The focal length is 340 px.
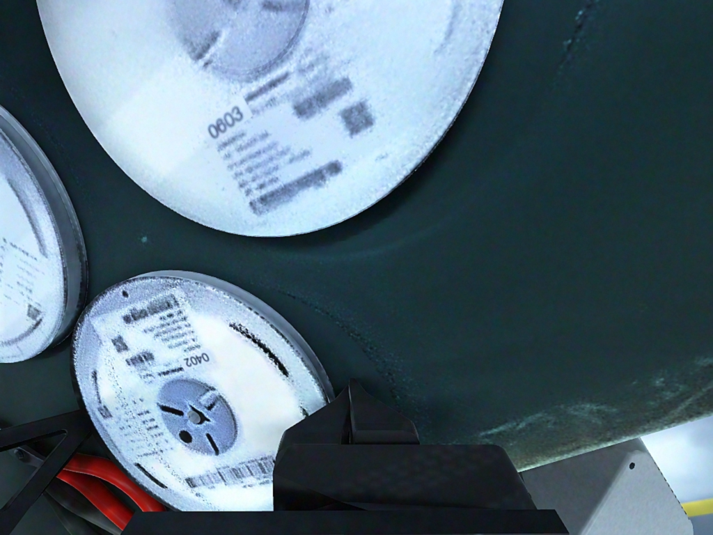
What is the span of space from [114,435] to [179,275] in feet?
0.428

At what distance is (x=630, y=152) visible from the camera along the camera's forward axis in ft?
0.408

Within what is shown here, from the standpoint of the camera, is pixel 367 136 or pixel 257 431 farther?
pixel 257 431

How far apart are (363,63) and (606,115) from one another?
0.089 metres

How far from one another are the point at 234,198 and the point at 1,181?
0.143m

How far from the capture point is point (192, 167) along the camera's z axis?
0.141m

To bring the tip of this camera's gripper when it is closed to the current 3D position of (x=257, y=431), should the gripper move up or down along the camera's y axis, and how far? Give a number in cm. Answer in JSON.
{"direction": "down", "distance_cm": 2.6}

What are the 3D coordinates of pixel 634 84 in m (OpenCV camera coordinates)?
(0.097, -0.064, 0.118)

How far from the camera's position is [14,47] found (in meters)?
0.170

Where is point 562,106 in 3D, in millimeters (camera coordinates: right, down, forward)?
(76, -59, 125)

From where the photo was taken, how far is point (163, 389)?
203 millimetres

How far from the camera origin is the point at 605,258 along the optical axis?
0.448ft

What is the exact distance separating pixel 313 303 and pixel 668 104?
0.160m

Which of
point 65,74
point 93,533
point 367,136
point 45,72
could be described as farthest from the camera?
point 93,533

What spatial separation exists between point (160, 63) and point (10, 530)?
25.8cm

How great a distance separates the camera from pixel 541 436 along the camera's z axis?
166 mm

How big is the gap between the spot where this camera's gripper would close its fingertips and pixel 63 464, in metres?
0.201

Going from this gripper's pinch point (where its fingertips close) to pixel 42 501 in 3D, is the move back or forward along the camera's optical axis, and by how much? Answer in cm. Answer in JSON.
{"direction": "forward", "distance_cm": 11.3}

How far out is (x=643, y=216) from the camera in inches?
5.09

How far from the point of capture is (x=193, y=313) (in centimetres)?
17.9

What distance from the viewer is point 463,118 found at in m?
0.133

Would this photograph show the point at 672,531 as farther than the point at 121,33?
Yes

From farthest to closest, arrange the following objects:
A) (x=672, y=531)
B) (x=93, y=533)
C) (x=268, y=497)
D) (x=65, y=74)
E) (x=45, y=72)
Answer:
(x=672, y=531)
(x=93, y=533)
(x=268, y=497)
(x=45, y=72)
(x=65, y=74)

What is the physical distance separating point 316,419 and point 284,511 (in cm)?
3.9

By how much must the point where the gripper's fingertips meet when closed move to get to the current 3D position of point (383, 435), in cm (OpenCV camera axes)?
(1.1, -1.5, -7.8)

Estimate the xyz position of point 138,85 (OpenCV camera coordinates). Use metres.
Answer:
(-0.087, -0.073, 0.136)

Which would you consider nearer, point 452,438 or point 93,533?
point 452,438
